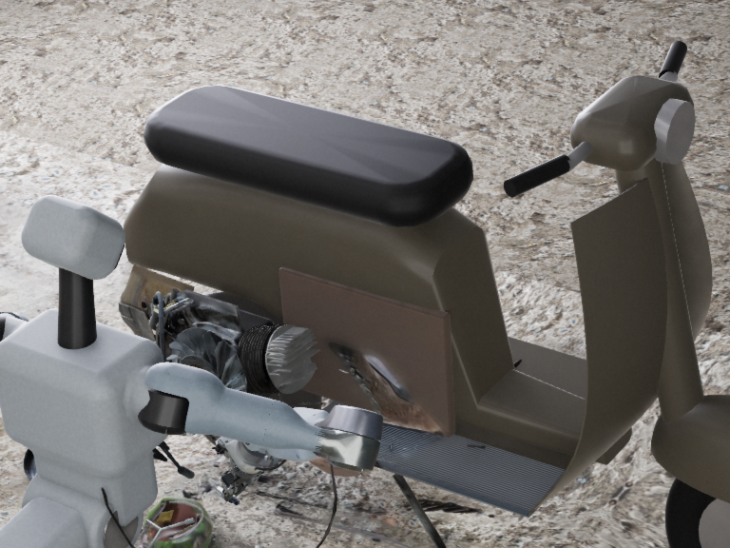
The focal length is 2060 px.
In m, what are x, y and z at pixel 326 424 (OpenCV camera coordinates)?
(-0.071, 0.276, 3.771)

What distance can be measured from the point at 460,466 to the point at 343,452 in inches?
22.93

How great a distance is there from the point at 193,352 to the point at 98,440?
0.696 m

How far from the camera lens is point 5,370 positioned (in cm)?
384.0

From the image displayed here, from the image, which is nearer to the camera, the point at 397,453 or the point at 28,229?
the point at 28,229

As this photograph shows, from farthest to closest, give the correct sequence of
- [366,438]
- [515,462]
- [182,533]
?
[182,533]
[515,462]
[366,438]

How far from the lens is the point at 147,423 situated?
3.742 m

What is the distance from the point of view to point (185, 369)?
374.8cm

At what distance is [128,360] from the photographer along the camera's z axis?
3.784m

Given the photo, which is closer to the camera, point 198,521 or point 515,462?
point 515,462

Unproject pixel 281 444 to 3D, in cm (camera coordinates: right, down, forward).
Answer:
(-15.1, 30.9, 373.4)

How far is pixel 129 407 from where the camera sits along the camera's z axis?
148.44 inches

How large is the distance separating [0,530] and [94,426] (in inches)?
12.57

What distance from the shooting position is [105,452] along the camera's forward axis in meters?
3.790

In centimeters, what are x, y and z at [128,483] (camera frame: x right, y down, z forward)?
(-44.9, 39.9, 391.7)

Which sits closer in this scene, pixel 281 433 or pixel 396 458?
pixel 281 433

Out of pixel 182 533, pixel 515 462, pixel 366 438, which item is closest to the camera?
pixel 366 438

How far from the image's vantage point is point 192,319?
450.2 centimetres

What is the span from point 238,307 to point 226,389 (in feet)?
2.310

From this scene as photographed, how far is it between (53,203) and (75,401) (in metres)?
0.363

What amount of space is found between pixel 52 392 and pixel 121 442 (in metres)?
0.156

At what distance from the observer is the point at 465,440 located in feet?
14.161

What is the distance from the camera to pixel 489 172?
600.4 centimetres
